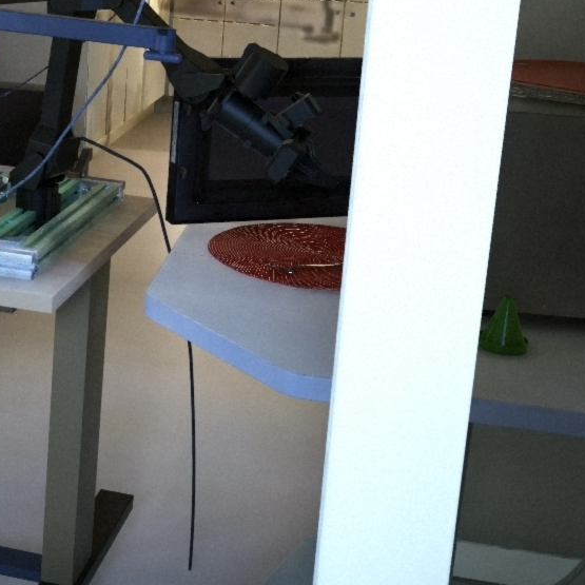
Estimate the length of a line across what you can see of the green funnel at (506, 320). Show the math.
Physical span ≈ 7.8 cm
Edge pixels: (501, 355), (510, 296)
Span in pixels = √((510 - 501)² + (355 - 296)²) = 60 px
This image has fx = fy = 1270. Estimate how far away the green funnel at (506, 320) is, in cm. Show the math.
Distance = focal length · physical span / span in pixels = 1270 · 7.8 / 60 = 165.1 cm
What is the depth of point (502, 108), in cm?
82.9
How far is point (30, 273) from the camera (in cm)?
182.5
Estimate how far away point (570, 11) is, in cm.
226.0
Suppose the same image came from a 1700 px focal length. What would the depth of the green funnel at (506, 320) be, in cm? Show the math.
Distance = focal length · physical span / span in pixels = 1700 · 7.8 / 60 = 221.0 cm
